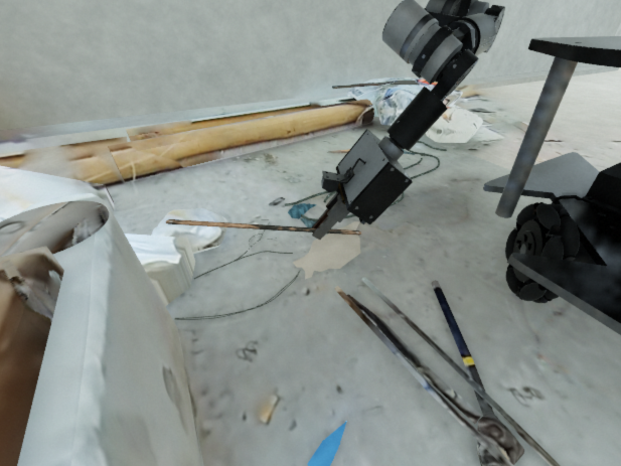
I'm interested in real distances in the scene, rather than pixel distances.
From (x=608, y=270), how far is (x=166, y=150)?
33.22 inches

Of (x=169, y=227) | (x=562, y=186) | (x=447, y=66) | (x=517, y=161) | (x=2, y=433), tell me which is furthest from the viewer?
(x=169, y=227)

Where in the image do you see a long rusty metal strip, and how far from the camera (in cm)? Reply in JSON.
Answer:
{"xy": [198, 223], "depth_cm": 47.3}

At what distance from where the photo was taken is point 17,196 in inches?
22.10

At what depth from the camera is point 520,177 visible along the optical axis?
0.313m

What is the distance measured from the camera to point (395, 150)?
1.287ft

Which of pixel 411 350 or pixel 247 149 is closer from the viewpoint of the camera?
pixel 411 350

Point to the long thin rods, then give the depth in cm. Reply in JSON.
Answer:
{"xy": [398, 311], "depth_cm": 36.9}

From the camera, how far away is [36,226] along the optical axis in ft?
0.789

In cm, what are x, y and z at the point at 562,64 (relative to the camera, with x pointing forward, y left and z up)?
(24.7, -23.6, 15.8)

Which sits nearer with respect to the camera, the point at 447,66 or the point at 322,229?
the point at 447,66

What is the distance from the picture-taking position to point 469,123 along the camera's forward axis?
894 millimetres

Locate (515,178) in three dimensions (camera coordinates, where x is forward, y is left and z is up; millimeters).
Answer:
(316, -242, 64)

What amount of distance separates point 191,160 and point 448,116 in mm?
802

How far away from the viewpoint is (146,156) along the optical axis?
0.730 m

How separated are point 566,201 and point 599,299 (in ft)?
0.639

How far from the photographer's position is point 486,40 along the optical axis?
17.13 inches

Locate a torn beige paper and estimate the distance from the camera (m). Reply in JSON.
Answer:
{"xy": [349, 247], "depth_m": 0.514}

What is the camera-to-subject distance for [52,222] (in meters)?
0.244

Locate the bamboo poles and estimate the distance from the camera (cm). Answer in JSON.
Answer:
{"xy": [134, 160], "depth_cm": 72.0}

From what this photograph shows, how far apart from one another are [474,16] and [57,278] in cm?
58.9
